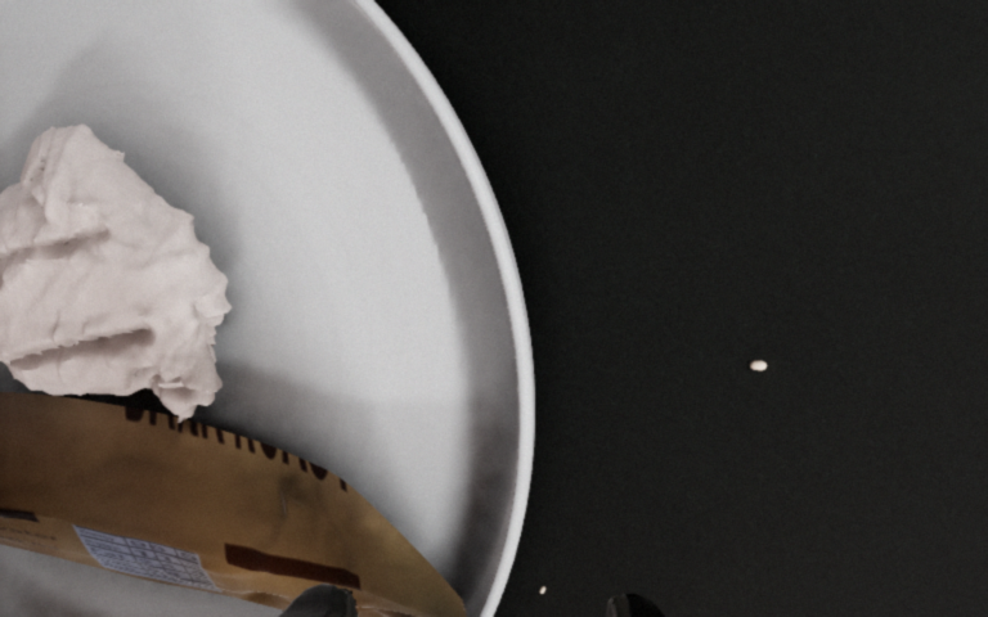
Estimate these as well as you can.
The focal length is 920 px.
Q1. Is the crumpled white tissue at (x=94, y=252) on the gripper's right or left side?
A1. Left.

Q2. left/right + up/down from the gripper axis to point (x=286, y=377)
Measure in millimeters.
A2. Left 40 mm; down 15 mm.

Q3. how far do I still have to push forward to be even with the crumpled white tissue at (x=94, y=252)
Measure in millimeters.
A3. Approximately 84 mm.

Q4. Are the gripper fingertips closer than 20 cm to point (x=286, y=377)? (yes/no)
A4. Yes.

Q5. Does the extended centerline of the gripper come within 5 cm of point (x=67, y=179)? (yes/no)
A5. No.

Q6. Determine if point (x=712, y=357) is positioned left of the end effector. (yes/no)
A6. No.

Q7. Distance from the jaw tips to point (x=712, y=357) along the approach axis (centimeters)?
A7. Approximately 6.6 cm.

